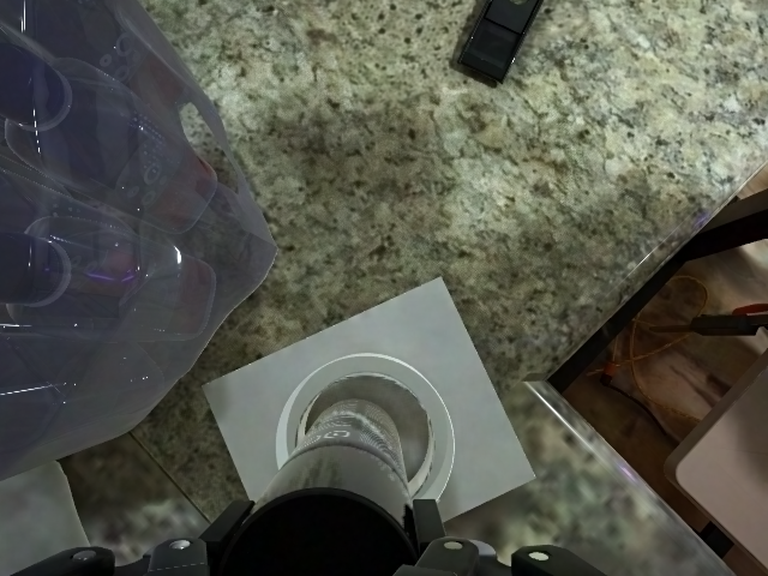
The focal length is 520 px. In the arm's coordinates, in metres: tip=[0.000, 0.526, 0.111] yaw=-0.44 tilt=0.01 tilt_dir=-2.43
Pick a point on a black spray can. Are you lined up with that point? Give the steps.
Black spray can: at (351, 419)
Where the gripper would land: (356, 446)
Error right in the image: about 0.001 m
Error up in the image: about 0.025 m
Image right, in the arm's axes = (cos(yaw), sin(yaw)) = (cos(-0.44), sin(-0.44)) = (0.905, -0.426)
Image up, in the arm's axes = (-sin(yaw), cos(yaw)) = (0.426, 0.905)
Move = error right * image right + error up * image up = 0.001 * (0.905, -0.426) + 0.025 * (0.426, 0.905) = (0.012, 0.022) m
New position = tip + move = (0.000, 0.526) + (0.012, 0.022) = (0.012, 0.548) m
Length of the move = sqrt(0.012^2 + 0.022^2) = 0.025 m
Lined up (within 0.02 m)? 0.025 >= 0.02, so no
